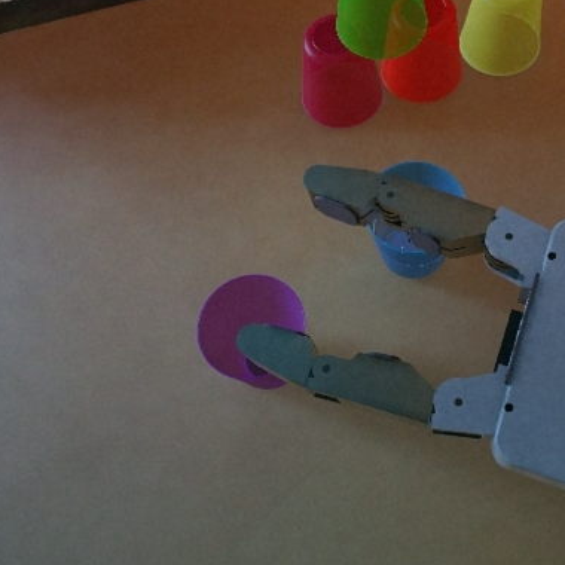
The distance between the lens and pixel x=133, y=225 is sixty-seven centimetres.
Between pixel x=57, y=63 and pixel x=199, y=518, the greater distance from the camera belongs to pixel x=57, y=63.
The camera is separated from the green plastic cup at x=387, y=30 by fifty-six centimetres.
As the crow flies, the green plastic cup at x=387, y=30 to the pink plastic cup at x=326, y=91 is nine centimetres.
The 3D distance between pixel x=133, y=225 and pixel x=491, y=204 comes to thirty-two centimetres.
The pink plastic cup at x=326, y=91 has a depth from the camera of sixty-three centimetres.
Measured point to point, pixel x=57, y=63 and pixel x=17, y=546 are forty-five centimetres apart.
